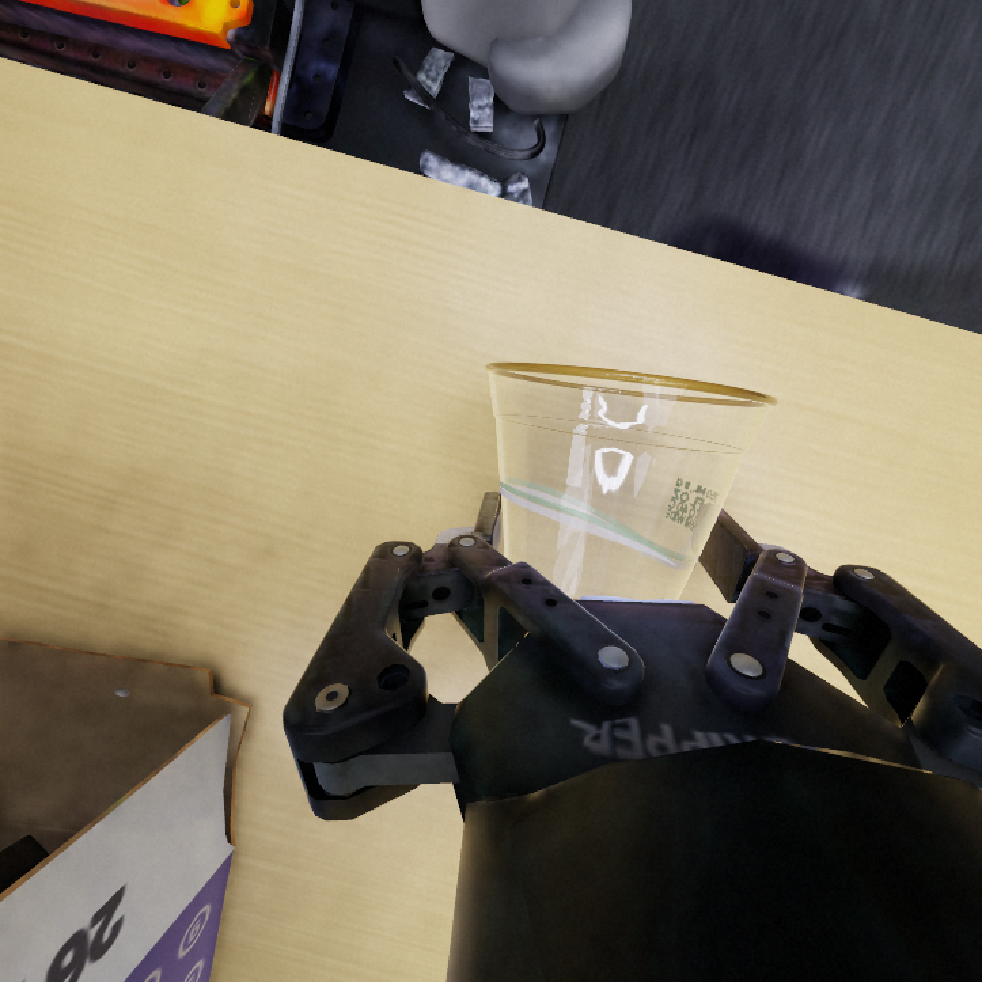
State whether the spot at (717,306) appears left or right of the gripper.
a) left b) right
b) right
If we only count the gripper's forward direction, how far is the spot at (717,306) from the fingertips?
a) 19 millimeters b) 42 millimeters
b) 42 millimeters
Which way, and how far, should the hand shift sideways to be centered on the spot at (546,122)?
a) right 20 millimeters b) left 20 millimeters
b) left 20 millimeters
